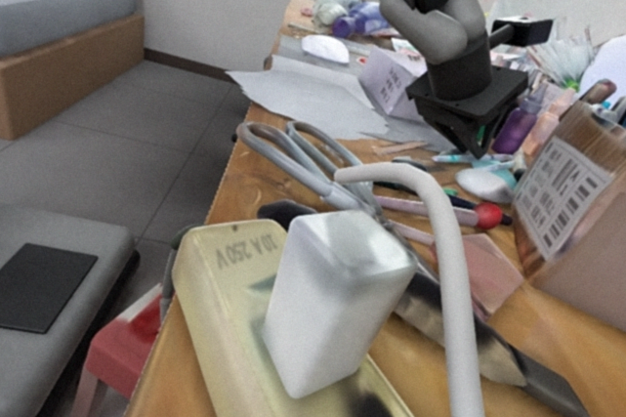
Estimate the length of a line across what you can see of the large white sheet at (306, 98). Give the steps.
Actual size ≈ 19.8 cm
Endpoints: (246, 72), (385, 133)
Size in pixels = √((385 - 246)² + (133 - 72)²) = 152 px
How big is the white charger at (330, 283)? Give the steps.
Actual size ≈ 6.1 cm
Endpoints: (278, 371), (371, 216)
Size in pixels = √((371 - 278)² + (371 - 216)²) = 181 px
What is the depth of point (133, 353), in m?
0.593
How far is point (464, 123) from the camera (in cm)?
35.7
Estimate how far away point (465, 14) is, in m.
0.317
